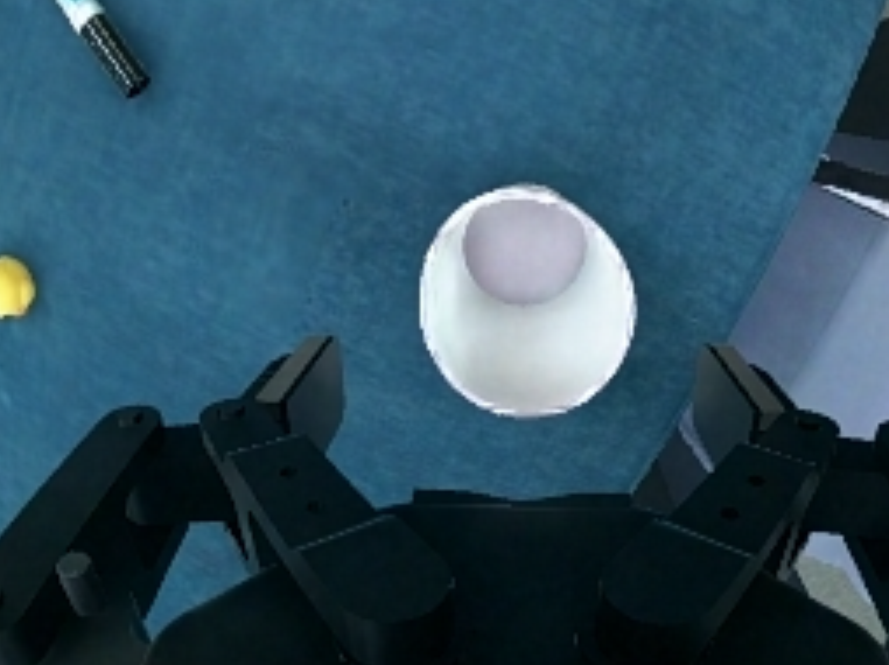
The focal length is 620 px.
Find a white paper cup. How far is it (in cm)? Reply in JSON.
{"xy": [491, 278], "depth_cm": 26.7}
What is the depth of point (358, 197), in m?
0.264
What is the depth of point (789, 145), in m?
0.256
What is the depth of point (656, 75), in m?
0.249
